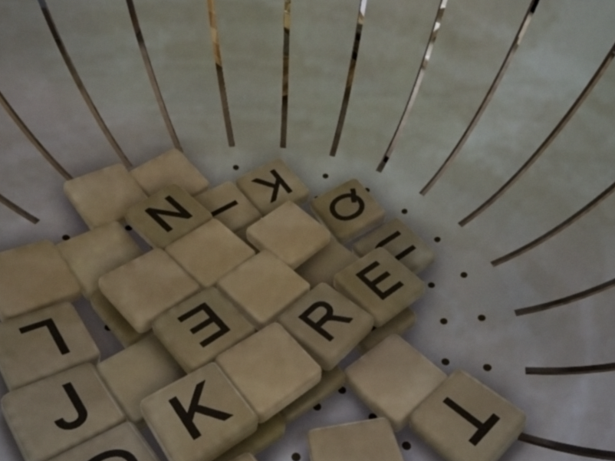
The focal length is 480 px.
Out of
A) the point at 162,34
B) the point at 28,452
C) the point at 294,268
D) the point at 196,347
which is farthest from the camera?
the point at 162,34

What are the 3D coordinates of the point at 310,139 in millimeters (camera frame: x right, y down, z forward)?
(1, -33, 174)

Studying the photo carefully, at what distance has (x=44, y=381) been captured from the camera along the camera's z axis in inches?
4.17

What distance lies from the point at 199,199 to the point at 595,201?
117mm

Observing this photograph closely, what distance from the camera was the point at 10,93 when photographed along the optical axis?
0.476 feet

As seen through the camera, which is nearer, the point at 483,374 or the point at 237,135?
the point at 483,374

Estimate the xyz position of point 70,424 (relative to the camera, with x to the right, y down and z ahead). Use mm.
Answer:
(-49, 40, 100)

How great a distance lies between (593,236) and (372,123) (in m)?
0.081

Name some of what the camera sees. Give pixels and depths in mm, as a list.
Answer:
- blank tile [370, 452]: 101 mm

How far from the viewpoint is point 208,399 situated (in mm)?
105

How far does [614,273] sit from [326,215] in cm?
8.1

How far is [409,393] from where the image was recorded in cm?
11.2

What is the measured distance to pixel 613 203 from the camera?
0.127 metres

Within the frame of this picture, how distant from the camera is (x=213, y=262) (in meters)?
0.134

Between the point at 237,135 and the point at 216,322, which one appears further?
the point at 237,135

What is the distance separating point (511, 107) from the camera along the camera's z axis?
15.2 centimetres

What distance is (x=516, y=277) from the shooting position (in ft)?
0.445
